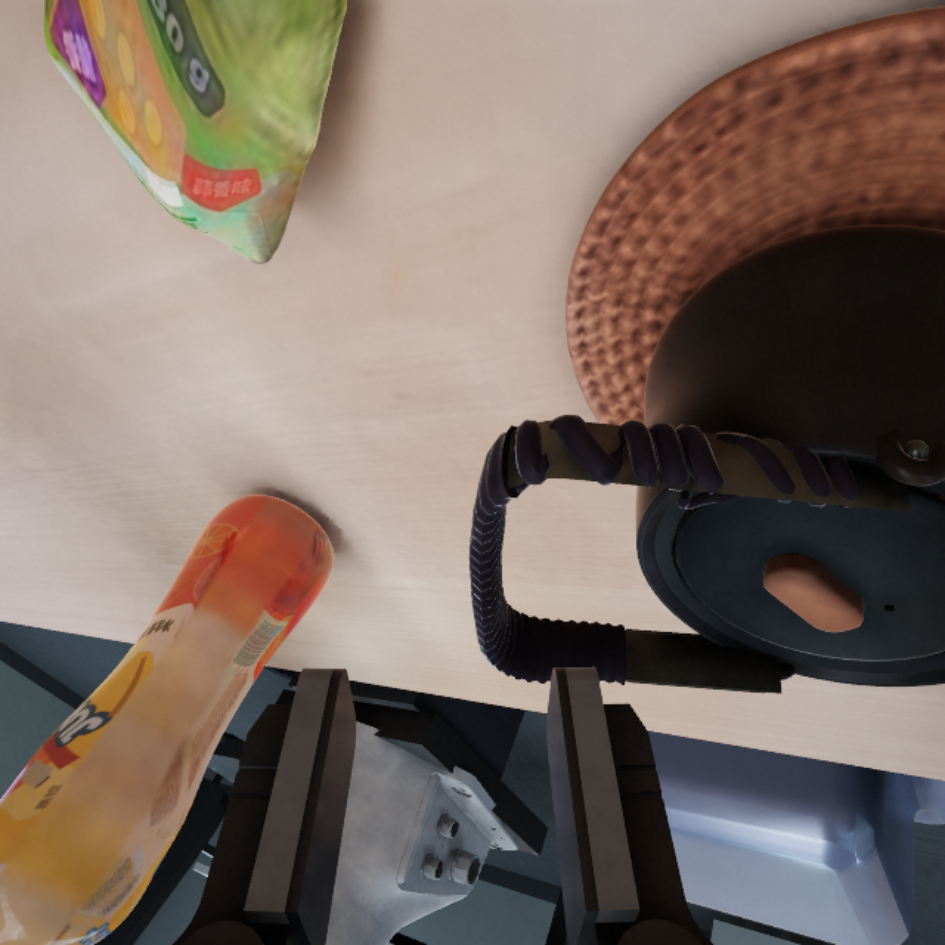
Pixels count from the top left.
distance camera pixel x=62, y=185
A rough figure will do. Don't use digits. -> Twenty-six centimetres
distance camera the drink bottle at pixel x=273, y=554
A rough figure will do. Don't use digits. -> Thirty-four centimetres
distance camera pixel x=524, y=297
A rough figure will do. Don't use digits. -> Twenty-two centimetres
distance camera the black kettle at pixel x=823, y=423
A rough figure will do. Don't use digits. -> Thirteen centimetres
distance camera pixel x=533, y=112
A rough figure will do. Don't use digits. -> Eighteen centimetres
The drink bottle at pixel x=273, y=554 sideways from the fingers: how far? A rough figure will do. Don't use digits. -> Left nine centimetres
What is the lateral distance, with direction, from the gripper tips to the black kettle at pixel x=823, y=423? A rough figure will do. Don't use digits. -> Right six centimetres
